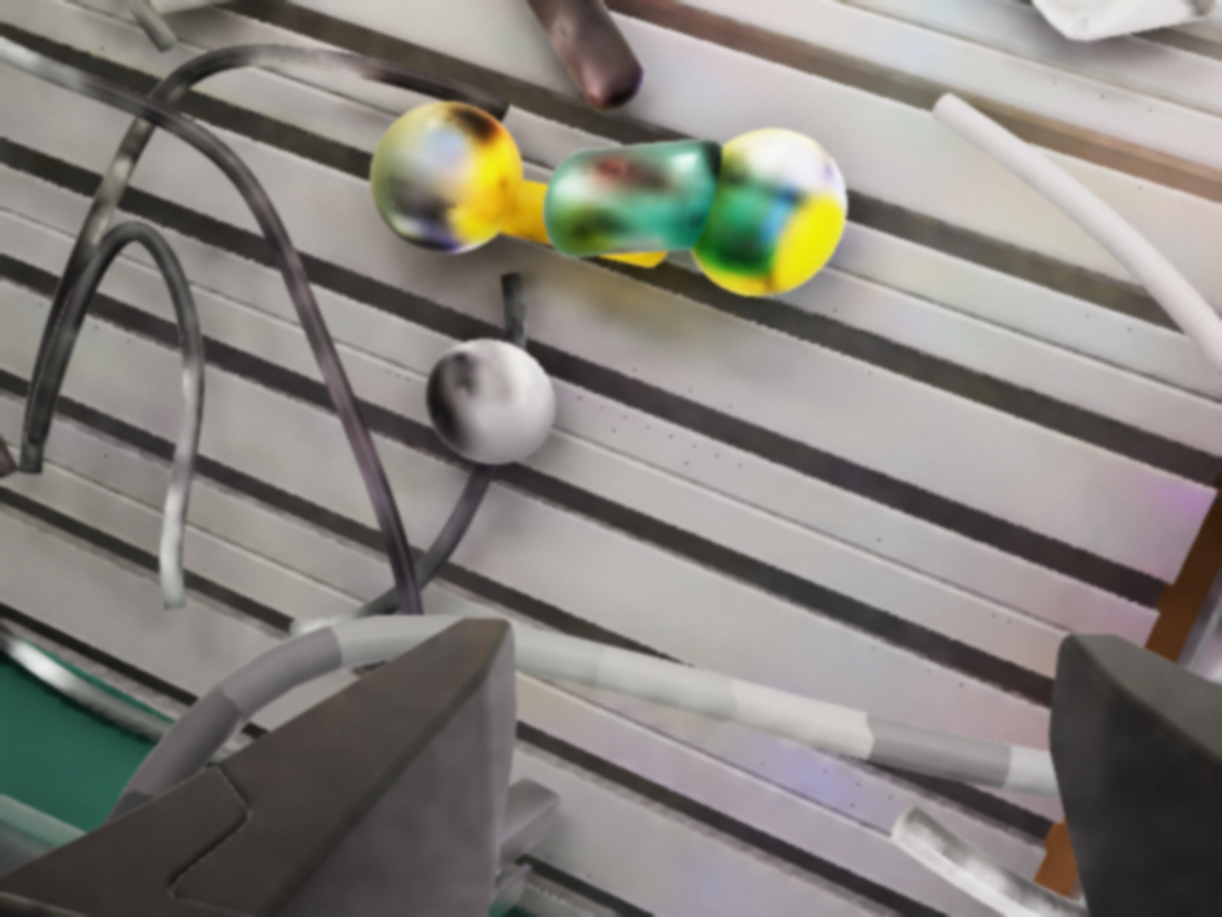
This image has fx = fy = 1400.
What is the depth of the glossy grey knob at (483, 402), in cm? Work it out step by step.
True size ≈ 3.0 cm
Opposite edges: (426, 402), (555, 402)
Apparent size = 555 − 426 = 129 px
Distance = focal length × true size ÷ apparent size = 1400 × 3.0 ÷ 129 = 32.6 cm
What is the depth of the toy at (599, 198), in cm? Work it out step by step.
True size ≈ 10.9 cm
Opposite edges: (370, 179), (845, 219)
Apparent size = √((845 − 370)² + (219 − 179)²) = 477 px
Distance = focal length × true size ÷ apparent size = 1400 × 10.9 ÷ 477 = 32.0 cm
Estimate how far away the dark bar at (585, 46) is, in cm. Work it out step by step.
True size ≈ 1.6 cm
Opposite edges: (562, 61), (618, 26)
Apparent size = √((618 − 562)² + (61 − 26)²) = 66 px
Distance = focal length × true size ÷ apparent size = 1400 × 1.6 ÷ 66 = 33.9 cm
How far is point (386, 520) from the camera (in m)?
0.335
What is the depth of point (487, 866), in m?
0.101
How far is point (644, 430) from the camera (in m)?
0.341
